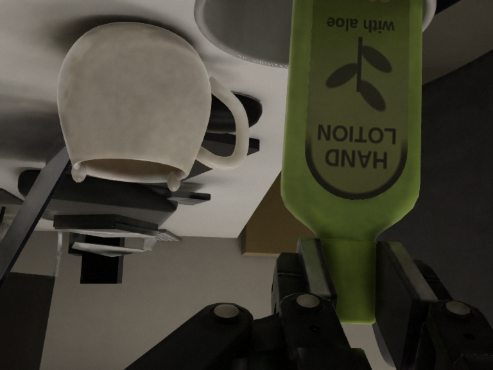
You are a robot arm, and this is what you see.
the cream round mug at column 162, row 94 how wide
I need it in mm. Number only.
150
Next, the distance between the laptop at column 39, row 194 and the green bottle at column 337, row 124. I need it in mm. Number only.
551
